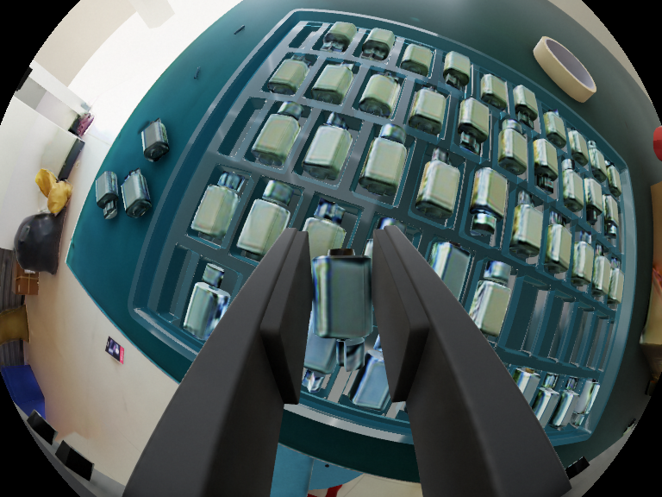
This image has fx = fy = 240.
Distance from the bare motor at (x=334, y=311) to the surface at (x=475, y=309)?
(A) 3.1 inches
(B) 1.5 inches

A

Kindly provide the distance between the surface at (x=216, y=283) and the surface at (x=546, y=416).
(A) 14.9 inches
(B) 26.4 inches
(C) 47.0 inches
(D) 8.4 inches

D

I want to know how far the bare motor at (x=334, y=311) is from the camera.
(A) 2.8 inches
(B) 1.3 inches

A

Could you check if the surface at (x=216, y=283) is closer to the camera than 3 inches?
(A) No
(B) Yes

A

Does the gap between the lens and the surface at (x=331, y=159) exceed 2.1 inches?
(A) No
(B) Yes

B

Tell me the distance from the camera to the surface at (x=584, y=266).
(A) 5.9 inches
(B) 3.8 inches
(C) 2.4 inches
(D) 9.2 inches

B

